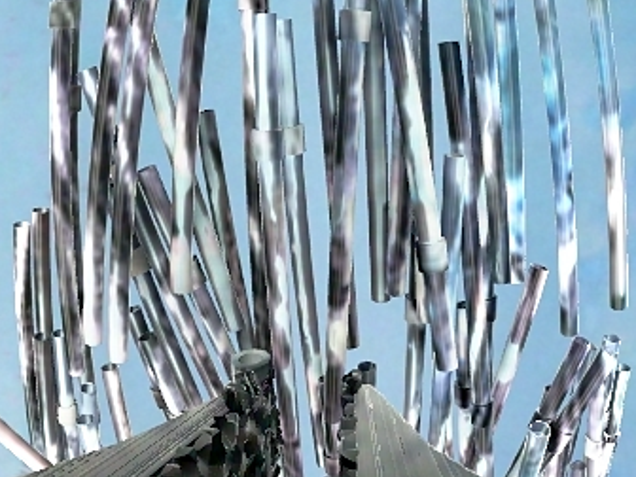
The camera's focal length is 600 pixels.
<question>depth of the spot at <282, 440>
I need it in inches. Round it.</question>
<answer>about 4 inches</answer>
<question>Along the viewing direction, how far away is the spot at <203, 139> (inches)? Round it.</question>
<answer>about 3 inches</answer>
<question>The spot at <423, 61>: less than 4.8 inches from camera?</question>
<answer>yes</answer>
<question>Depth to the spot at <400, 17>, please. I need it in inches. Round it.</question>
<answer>about 3 inches</answer>
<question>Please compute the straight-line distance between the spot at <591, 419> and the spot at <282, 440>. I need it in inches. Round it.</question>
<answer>about 2 inches</answer>
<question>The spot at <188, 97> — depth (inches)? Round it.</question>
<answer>about 3 inches</answer>
